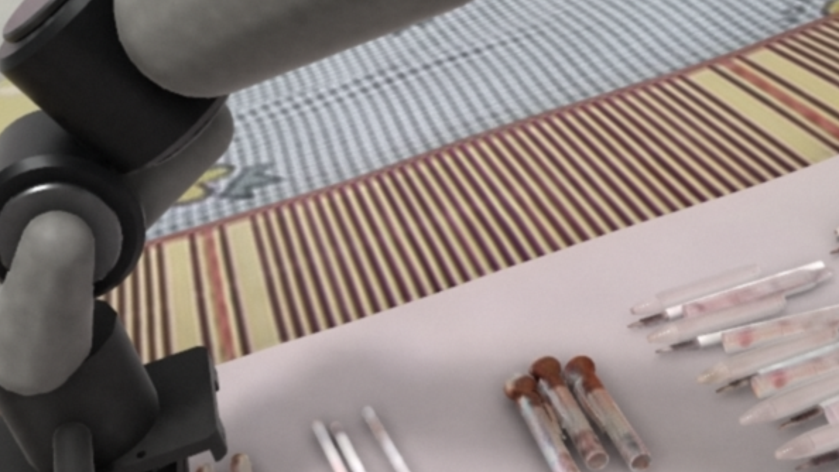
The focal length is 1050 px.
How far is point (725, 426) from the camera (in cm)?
49.2
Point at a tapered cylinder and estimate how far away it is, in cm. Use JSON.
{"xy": [760, 305], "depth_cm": 54.2}
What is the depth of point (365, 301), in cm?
65.2
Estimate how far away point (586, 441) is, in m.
0.491
